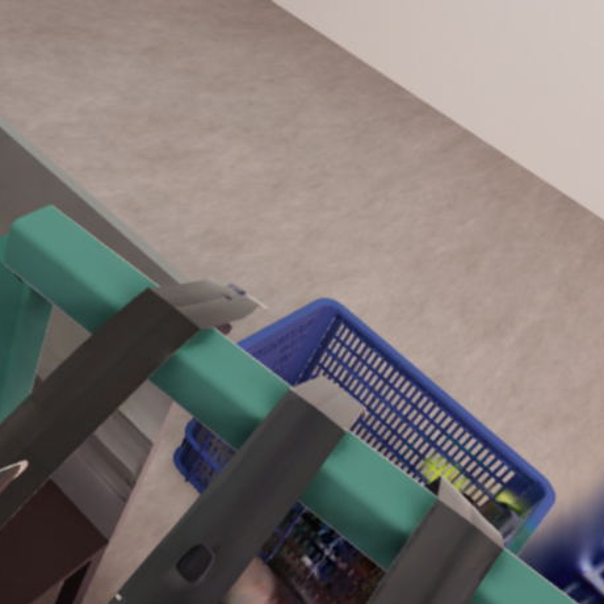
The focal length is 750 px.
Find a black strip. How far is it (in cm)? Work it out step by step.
Pixel: (160, 592)
Edge pixels: (199, 496), (261, 547)
Apparent span = √((261 - 199)² + (547 - 496)²) = 80 px
Physical span ≈ 3.1 cm
Distance from the camera = focal length × physical span / apparent span = 750 × 3.1 / 80 = 29.1 cm
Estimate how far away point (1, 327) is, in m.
0.404
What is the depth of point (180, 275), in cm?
84.1
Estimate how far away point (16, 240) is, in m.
0.363
